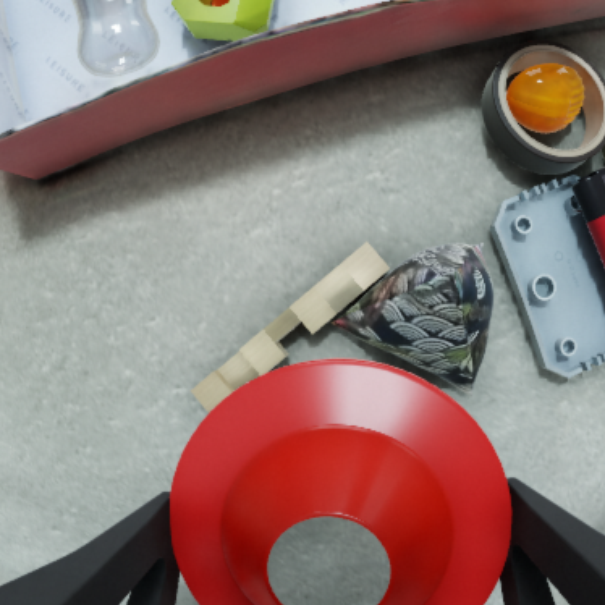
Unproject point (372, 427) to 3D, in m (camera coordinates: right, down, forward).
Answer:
(0.013, 0.023, 0.096)

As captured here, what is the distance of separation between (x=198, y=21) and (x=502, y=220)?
130 mm

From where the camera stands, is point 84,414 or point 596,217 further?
point 84,414

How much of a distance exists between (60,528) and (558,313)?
0.21 metres

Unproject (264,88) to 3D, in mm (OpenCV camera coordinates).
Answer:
(-13, -75, 178)

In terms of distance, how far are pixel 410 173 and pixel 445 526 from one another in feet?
0.43

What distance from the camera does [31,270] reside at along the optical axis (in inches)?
7.76

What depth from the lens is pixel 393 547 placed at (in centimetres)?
8.0

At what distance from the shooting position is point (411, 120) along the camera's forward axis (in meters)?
0.19

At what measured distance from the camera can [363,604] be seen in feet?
0.60

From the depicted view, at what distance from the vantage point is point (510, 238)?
0.18 m

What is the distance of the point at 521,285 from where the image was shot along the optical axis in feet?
0.58

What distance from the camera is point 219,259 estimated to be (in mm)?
192

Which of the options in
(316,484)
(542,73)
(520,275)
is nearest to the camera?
(316,484)

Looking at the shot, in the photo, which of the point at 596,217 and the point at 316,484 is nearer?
the point at 316,484

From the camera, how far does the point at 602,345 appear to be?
0.18 meters
